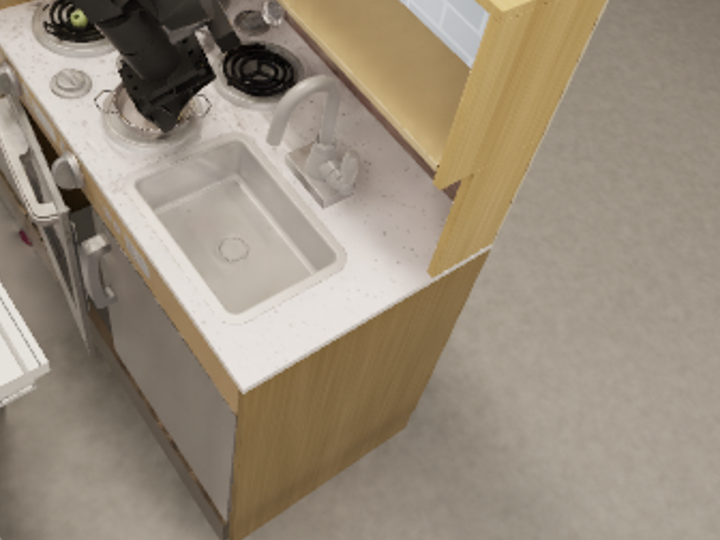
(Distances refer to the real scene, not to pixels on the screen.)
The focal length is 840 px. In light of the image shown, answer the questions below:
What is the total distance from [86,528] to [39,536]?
0.072 meters

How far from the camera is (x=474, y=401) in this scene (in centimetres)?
167.7

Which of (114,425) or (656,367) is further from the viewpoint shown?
(656,367)

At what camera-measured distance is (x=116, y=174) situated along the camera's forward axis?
1091 mm

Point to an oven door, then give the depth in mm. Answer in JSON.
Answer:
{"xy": [50, 219], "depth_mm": 1202}

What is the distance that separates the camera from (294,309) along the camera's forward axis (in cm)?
102.0

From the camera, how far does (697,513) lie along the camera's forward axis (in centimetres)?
161.3

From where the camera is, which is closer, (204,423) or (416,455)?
(204,423)

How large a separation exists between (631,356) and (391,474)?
1.953 ft

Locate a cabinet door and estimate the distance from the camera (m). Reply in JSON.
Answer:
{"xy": [211, 421], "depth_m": 1.159}

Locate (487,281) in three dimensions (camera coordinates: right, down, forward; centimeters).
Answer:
(28.0, 2.5, 184.0)

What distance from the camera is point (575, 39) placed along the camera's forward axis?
804 millimetres

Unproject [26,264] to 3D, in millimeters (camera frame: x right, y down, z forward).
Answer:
(-653, -12, 1703)

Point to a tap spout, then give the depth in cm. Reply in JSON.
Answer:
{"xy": [328, 136], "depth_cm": 105.6}

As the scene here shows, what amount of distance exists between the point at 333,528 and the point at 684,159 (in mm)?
1321

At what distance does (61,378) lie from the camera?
1.585 meters

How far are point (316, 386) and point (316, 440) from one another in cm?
21.9

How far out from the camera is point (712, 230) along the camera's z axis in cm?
202.2

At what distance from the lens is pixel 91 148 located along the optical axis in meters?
1.108

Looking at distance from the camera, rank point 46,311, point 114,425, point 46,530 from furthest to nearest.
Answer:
point 46,311 > point 114,425 > point 46,530
